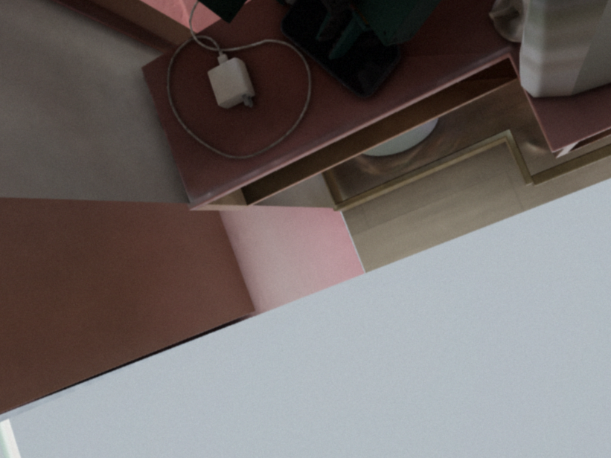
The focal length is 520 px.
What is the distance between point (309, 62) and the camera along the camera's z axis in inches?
27.89

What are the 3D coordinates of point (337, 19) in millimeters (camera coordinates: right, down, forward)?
(39, -259, 636)

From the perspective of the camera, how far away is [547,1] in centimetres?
38.3

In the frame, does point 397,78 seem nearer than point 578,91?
No

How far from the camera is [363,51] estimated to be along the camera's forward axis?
0.667 meters

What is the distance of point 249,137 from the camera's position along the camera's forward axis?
0.744 m

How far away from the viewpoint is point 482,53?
0.627 m

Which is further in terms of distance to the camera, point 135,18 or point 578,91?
point 135,18

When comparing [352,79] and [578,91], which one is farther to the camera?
[352,79]

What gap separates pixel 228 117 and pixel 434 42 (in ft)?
0.994

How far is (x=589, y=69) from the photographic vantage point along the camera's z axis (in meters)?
0.521

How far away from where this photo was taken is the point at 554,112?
0.601m

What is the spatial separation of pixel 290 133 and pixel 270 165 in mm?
53

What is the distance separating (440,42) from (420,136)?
2.456 feet

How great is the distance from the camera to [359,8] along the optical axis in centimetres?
57.6

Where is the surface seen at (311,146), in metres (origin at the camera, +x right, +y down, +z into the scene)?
(0.008, -0.114, 0.711)

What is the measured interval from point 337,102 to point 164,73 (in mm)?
280

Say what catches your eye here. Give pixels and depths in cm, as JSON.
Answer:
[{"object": "white charger plug", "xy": [234, 72], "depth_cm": 71.9}]
